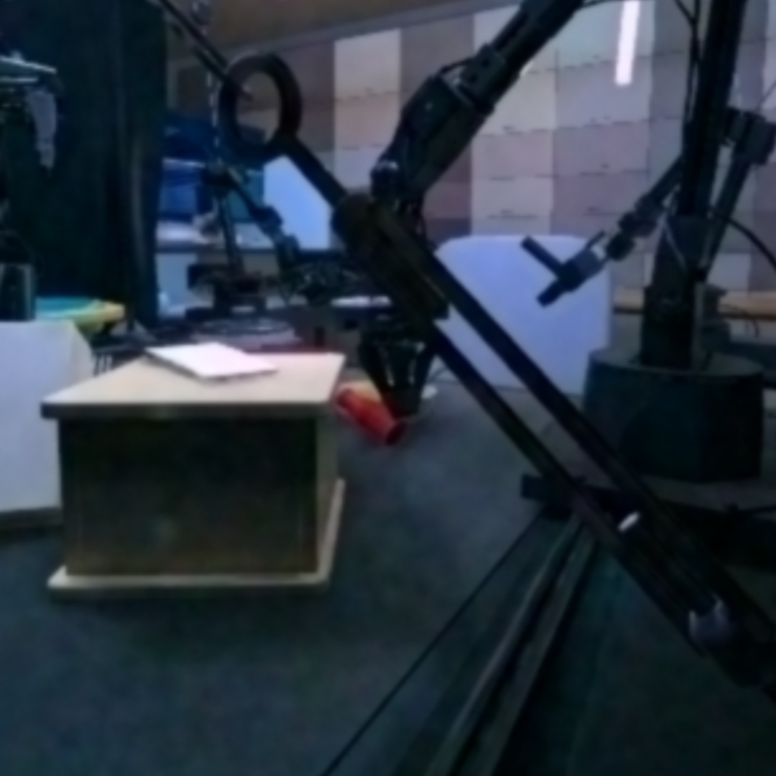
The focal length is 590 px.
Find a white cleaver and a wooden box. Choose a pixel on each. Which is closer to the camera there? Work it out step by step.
White cleaver: pixel (224, 363), depth ≈ 38.4 cm
Wooden box: pixel (140, 516), depth ≈ 32.0 cm
Depths: 32.0 < 38.4
Closer: wooden box
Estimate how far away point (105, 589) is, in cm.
31.5
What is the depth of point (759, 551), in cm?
38.1
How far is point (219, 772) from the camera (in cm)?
21.4
